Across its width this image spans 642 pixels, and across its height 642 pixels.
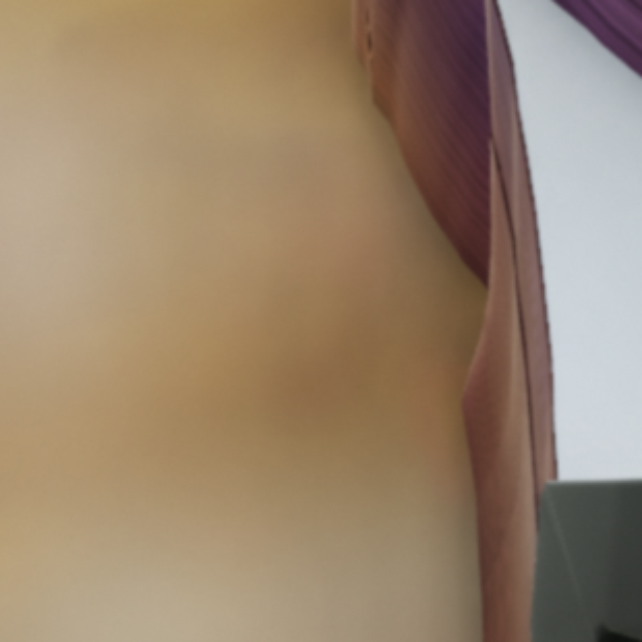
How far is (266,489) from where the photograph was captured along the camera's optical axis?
0.863ft

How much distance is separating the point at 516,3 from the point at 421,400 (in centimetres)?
10.6

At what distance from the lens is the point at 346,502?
26.3 centimetres

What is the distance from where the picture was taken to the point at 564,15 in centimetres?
20.7

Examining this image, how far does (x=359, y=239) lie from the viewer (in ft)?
0.989

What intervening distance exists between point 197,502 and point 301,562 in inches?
1.14

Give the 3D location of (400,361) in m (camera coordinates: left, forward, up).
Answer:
(-0.020, 0.283, -0.011)

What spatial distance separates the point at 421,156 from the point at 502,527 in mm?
106

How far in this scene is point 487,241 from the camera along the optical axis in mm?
278

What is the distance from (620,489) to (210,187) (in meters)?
0.247

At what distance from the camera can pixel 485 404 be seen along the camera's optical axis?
25.7cm

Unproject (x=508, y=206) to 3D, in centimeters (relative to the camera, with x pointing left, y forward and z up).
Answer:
(-3.6, 21.5, 2.2)

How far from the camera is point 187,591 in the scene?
0.249 metres

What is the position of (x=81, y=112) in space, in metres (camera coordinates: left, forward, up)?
(0.070, 0.318, 0.061)

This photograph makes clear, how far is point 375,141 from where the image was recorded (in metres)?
0.319

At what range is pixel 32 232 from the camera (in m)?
0.296
